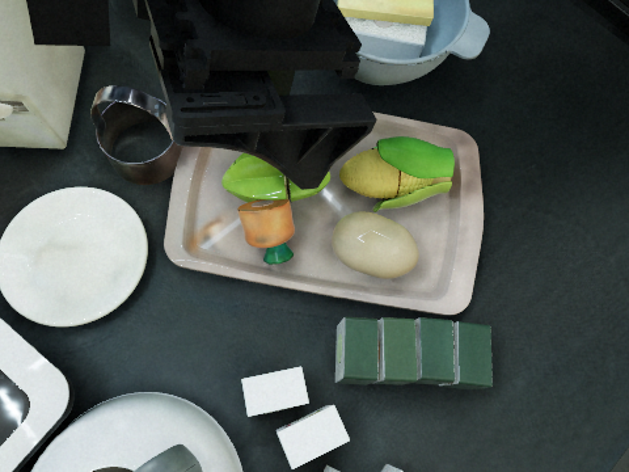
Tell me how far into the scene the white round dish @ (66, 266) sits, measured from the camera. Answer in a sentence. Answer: I'd estimate 333 mm.
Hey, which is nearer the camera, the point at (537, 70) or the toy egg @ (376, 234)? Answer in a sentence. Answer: The toy egg @ (376, 234) is nearer.
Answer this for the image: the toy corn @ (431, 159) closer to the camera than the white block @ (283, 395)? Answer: no
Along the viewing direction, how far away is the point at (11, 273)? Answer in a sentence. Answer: The camera is 322 mm from the point at (11, 273).
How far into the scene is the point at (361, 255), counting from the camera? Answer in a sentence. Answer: I'd estimate 320 mm.
